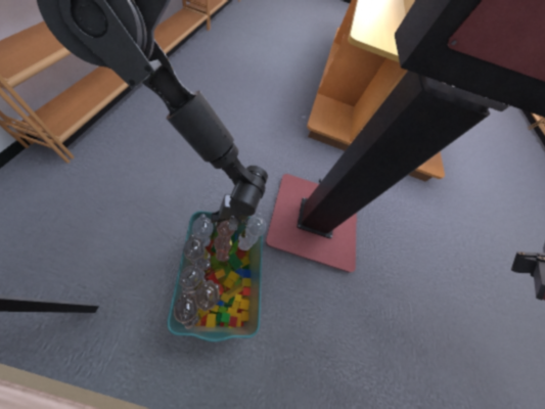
How far back from the lens is pixel (341, 205)? Give it in mm.
=> It's 856 mm away.
Find the depth of the bear coin bank at (185, 313). Give it in mm.
=> Approximately 583 mm.
Calculate the distance from the bear coin bank at (185, 313) to pixel (111, 402). Give it in mm.
=> They're about 467 mm apart.
Given pixel (111, 402) and pixel (329, 79), return the one closer to the camera.
=> It looks like pixel (111, 402) is nearer.
What's the range from the camera to pixel (222, 349)? Give it in mm.
=> Its depth is about 781 mm.
Next: pixel (227, 209) or pixel (468, 353), which is closer to the camera?
=> That's pixel (227, 209).
From the camera, how far is pixel (343, 291)? Give it in mm.
=> 1016 mm from the camera.
